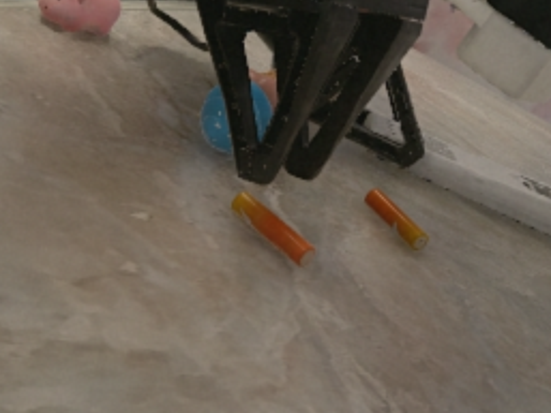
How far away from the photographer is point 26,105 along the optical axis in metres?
0.388

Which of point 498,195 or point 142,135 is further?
point 498,195

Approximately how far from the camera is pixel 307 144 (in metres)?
0.395

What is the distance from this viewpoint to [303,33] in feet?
1.100

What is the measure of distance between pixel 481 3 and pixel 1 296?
0.184 meters

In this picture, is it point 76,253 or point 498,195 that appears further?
point 498,195

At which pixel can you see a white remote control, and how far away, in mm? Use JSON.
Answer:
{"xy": [515, 200], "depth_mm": 570}

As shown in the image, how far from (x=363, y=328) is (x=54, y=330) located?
137 mm

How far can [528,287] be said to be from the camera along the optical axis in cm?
48.1

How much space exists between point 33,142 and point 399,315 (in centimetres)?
16.8

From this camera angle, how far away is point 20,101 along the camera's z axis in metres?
0.389

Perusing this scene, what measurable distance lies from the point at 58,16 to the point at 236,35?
17.9 cm

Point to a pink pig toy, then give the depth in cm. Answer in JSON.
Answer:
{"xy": [95, 9], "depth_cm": 50.6}

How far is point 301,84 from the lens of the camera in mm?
337

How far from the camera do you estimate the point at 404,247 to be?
0.450 metres

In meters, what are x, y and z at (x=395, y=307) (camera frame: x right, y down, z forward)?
(0.050, 0.043, 0.382)

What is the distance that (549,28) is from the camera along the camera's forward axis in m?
0.297

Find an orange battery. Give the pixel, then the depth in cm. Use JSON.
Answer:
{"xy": [290, 247], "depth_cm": 36.9}

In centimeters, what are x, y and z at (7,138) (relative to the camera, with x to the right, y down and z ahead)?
(-10.8, -2.8, 35.2)

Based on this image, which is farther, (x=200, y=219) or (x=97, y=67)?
(x=97, y=67)
